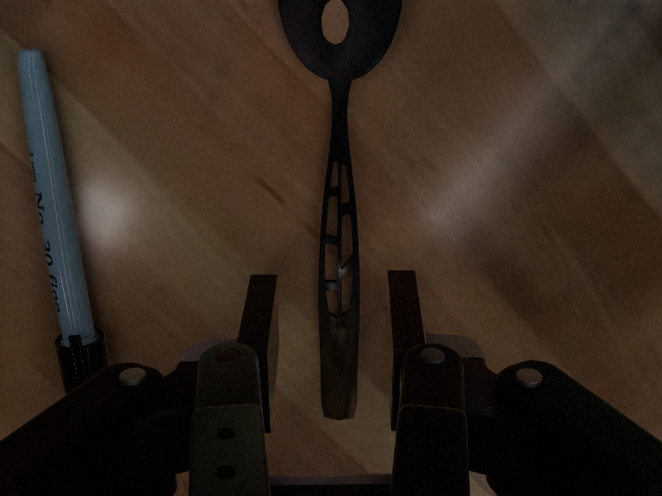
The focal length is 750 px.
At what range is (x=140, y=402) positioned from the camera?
139mm

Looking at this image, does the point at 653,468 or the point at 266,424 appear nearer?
the point at 653,468

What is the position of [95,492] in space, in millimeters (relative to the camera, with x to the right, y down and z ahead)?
(-46, 48, 147)

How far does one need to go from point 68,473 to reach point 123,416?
14mm

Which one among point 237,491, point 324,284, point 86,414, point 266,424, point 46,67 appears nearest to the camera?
point 237,491

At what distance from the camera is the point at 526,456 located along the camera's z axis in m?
0.144

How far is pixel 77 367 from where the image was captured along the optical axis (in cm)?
23.4

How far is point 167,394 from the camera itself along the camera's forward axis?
0.485 feet

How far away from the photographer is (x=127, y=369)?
14.5 cm

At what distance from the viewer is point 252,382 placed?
14.2 cm

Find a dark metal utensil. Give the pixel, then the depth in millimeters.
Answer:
(366, 40), 208 millimeters

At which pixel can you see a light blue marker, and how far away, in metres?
(63, 254), 0.224 metres

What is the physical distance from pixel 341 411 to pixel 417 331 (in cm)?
10.4

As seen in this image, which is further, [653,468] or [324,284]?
[324,284]

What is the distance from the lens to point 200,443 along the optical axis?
0.394ft

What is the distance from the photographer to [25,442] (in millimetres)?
126

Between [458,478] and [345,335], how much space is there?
0.134 metres

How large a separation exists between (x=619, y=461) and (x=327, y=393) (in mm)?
144

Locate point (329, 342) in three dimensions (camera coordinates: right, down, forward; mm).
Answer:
(0, 31, 248)
